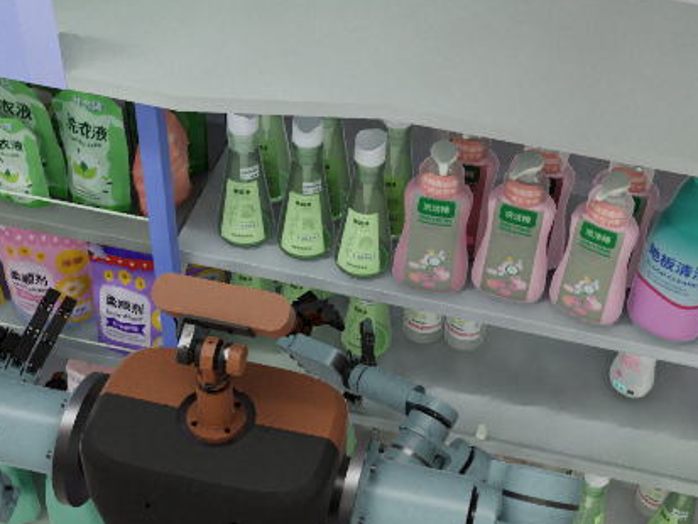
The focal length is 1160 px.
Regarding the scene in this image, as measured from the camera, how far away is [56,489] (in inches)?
54.71

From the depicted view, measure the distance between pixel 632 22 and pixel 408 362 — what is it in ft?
2.313

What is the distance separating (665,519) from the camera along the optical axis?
6.565 feet

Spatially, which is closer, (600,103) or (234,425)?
(234,425)

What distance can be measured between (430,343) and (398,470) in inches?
25.91

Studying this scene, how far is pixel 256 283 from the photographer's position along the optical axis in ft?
6.471

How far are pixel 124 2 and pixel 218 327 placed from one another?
1.708ft

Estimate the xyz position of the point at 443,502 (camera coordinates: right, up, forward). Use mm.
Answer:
(110, -280, 1338)

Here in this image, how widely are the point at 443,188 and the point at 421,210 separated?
0.051 meters

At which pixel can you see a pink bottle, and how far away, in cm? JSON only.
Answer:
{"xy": [425, 256], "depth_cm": 162.8}

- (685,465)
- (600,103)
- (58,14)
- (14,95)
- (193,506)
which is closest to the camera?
(193,506)

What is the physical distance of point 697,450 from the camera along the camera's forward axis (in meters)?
1.862

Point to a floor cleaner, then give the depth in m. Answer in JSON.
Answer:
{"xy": [681, 239], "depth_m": 1.506}

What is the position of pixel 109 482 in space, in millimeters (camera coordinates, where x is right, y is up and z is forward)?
(-270, -249, 1327)

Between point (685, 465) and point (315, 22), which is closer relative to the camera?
point (315, 22)

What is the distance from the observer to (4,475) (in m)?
1.807

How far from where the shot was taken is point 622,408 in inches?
75.63

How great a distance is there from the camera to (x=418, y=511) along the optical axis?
1338 millimetres

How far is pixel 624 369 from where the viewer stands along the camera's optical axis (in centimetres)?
189.6
